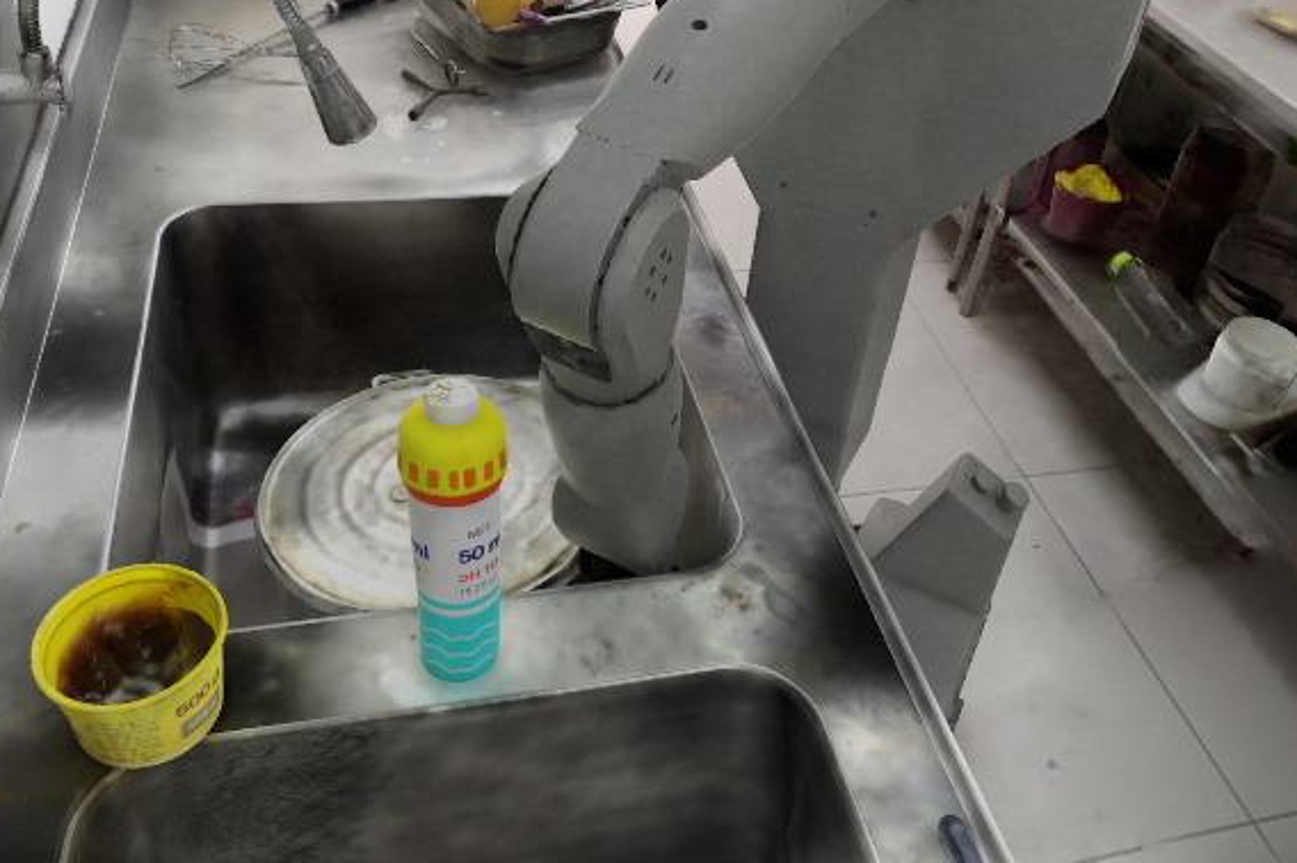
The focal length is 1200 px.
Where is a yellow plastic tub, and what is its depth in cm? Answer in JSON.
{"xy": [158, 702], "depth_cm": 78.0}
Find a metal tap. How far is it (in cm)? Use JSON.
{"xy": [35, 83], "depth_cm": 95.4}
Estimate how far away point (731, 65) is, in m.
0.79
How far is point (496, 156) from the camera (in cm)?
155.3
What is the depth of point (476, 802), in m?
0.97
